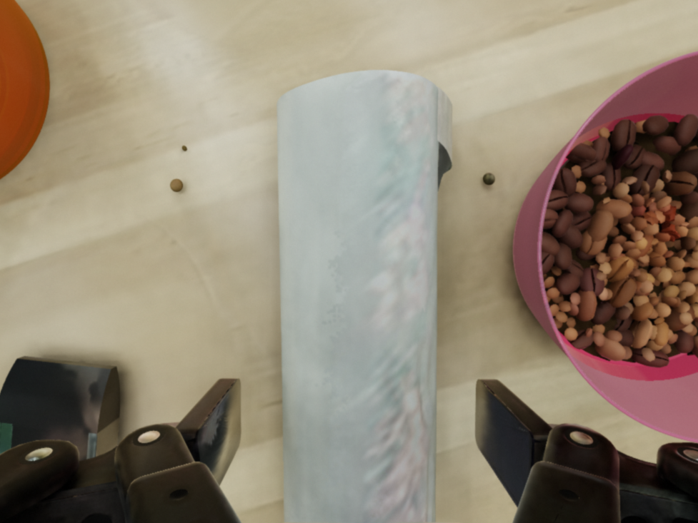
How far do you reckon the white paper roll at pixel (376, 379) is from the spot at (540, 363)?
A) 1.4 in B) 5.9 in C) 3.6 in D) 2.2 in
C) 3.6 in

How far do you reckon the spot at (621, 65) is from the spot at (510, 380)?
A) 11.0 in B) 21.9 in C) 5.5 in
C) 5.5 in

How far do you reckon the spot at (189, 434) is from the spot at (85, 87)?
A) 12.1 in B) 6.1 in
B) 6.1 in

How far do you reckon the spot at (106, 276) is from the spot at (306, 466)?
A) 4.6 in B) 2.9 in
A) 4.6 in

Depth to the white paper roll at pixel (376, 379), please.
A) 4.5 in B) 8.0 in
A) 4.5 in

